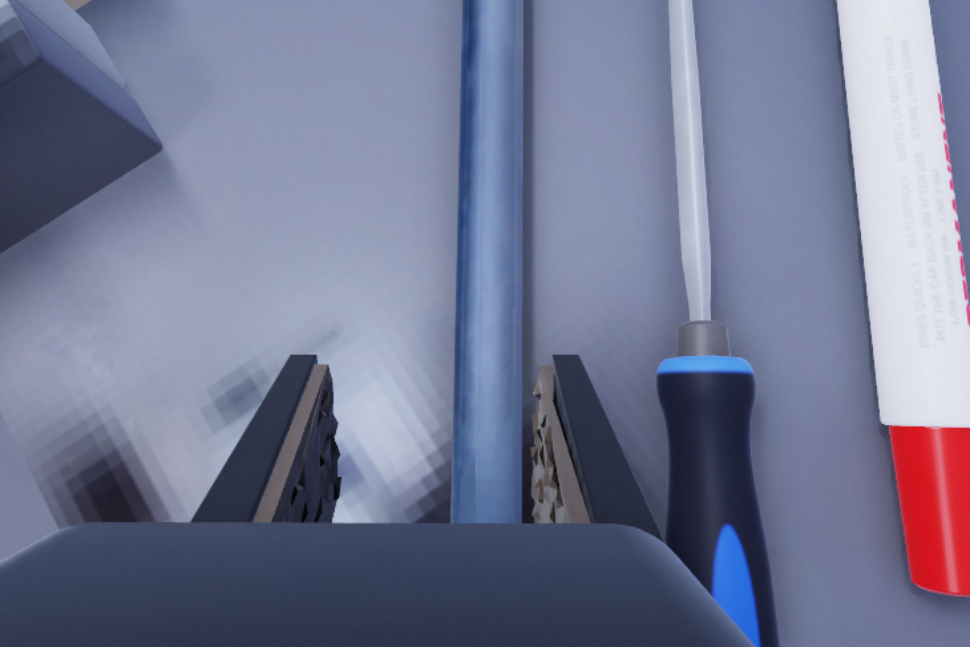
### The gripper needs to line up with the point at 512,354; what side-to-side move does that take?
Right by 0.6in.

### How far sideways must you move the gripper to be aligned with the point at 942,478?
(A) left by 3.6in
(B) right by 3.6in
B

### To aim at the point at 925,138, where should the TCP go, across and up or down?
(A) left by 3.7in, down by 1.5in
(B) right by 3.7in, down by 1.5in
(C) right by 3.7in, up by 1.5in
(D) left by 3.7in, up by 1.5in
C

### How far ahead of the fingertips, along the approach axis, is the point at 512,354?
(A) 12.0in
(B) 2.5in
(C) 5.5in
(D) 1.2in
D

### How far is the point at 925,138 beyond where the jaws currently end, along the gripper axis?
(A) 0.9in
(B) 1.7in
B

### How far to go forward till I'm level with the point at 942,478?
0.5in.

